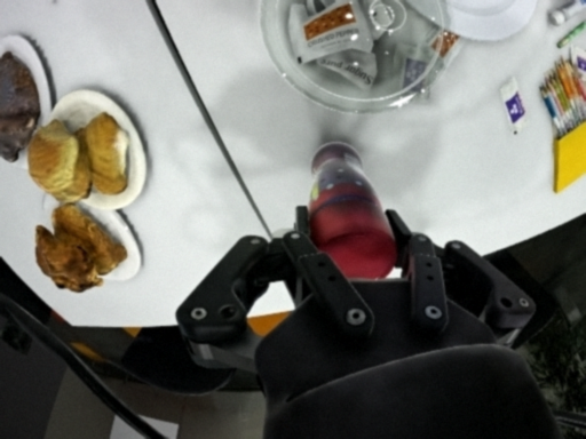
Lining my fingers up with the golden bread roll at x=55, y=176 takes a sideways move of 26.1 centimeters to the left.
Lining my fingers up with the yellow pencil holder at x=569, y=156 takes a sideways move of 32.8 centimeters to the right.
Lining my fingers up with the brown bread at x=53, y=254 takes a sideways move of 33.4 centimeters to the left.
In the camera picture, the jaws need to travel toward the golden bread roll at x=55, y=176 by going up.
